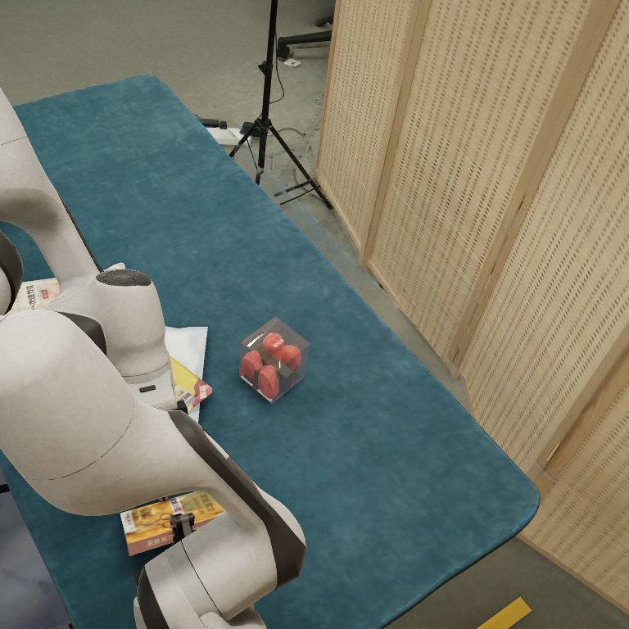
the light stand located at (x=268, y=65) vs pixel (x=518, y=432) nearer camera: Pixel (x=518, y=432)
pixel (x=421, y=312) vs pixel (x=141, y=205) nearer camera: Pixel (x=141, y=205)
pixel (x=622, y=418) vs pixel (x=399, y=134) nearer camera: Pixel (x=622, y=418)
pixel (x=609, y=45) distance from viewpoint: 1.4 metres
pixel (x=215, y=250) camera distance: 1.5 metres
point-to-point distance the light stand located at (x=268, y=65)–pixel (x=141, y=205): 0.8 metres
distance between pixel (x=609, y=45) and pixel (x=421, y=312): 1.1 metres
